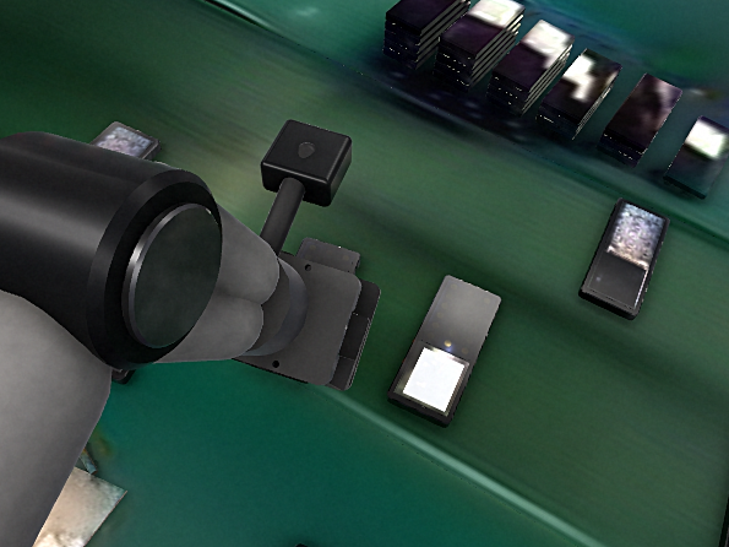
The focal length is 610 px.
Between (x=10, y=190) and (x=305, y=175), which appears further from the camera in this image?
(x=305, y=175)

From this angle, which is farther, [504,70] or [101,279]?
[504,70]

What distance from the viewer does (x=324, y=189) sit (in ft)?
1.126

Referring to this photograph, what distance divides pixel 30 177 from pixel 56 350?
4.9 centimetres

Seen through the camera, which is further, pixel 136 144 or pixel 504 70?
pixel 504 70

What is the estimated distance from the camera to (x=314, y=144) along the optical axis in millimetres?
355

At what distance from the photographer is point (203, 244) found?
0.201 m

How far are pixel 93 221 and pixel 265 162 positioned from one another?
18.5 cm

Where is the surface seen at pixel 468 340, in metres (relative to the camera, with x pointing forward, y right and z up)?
(0.492, 0.084, -0.054)

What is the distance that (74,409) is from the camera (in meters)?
0.172

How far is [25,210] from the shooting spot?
0.565 ft

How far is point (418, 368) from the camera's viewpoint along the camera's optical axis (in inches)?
18.78

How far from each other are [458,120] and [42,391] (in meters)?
0.552

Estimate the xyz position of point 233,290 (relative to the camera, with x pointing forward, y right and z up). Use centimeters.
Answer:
(28.5, -5.9, -0.8)

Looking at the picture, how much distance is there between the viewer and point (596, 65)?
66.0 centimetres

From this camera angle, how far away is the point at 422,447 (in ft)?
1.496

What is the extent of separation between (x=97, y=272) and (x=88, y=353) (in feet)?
0.087

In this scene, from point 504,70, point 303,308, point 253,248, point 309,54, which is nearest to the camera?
point 253,248

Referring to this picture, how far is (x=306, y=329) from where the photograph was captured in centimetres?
34.8

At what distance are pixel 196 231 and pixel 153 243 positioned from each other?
0.021 metres

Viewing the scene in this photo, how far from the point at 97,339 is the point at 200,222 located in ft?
0.150

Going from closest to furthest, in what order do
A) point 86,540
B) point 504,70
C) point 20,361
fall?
point 20,361 < point 86,540 < point 504,70

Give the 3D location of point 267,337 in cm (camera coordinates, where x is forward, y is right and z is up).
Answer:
(30.4, -4.7, -3.2)
